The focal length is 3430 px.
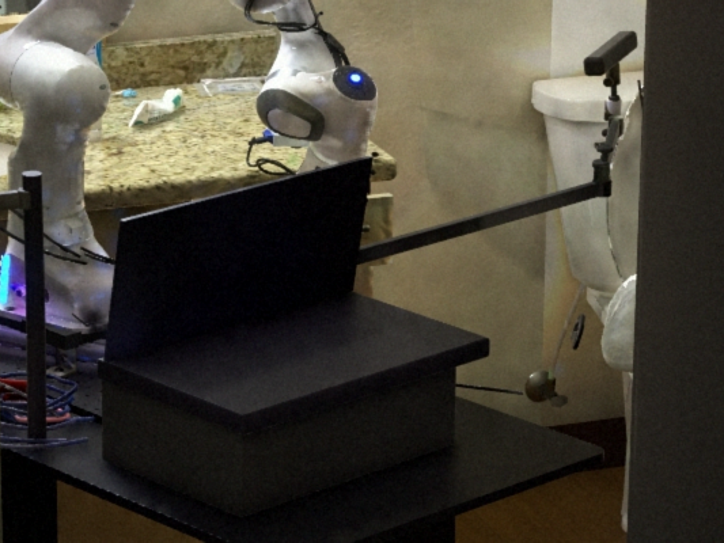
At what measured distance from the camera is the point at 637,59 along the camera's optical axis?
6.279 meters

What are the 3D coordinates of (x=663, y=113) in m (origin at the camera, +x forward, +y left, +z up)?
(3.627, -0.319, 0.167)

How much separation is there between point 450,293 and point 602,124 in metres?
0.455

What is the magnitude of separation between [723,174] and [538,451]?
114.8 centimetres

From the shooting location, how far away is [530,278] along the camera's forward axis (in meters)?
6.333

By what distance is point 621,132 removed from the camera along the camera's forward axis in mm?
5299

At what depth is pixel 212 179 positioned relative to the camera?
5.413 m

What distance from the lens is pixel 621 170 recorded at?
604.1cm

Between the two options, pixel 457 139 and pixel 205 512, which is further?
pixel 457 139

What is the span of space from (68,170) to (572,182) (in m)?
1.514

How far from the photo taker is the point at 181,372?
14.587 feet

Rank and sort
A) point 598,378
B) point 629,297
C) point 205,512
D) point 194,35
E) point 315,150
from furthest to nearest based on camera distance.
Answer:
1. point 598,378
2. point 194,35
3. point 315,150
4. point 629,297
5. point 205,512

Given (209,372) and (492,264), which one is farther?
(492,264)

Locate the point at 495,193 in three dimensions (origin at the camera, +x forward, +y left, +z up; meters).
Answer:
(6.254, -0.243, 0.143)

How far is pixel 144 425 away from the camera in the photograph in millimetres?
4455

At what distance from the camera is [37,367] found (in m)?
4.551

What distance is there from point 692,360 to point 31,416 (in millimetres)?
1239
